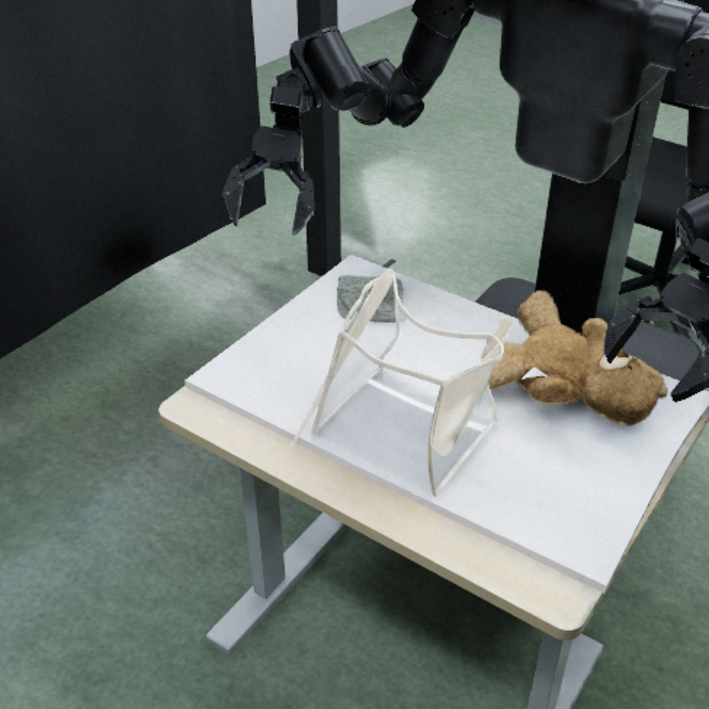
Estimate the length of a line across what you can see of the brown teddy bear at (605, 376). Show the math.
Actual size ≈ 25.1 cm
Edge pixels: (523, 342), (659, 399)
Size in the image = √((659 - 523)² + (399 - 342)²) = 147 px
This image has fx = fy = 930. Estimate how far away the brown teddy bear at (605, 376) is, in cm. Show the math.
Distance = focal length × actual size / size in the image = 930 × 25.1 / 147 = 158.8 cm
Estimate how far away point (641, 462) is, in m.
1.548
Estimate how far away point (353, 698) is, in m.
1.880
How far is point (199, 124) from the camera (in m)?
2.544
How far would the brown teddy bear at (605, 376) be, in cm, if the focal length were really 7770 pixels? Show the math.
Distance = focal length × actual size / size in the image = 7770 × 25.1 / 147 = 1326.7 cm
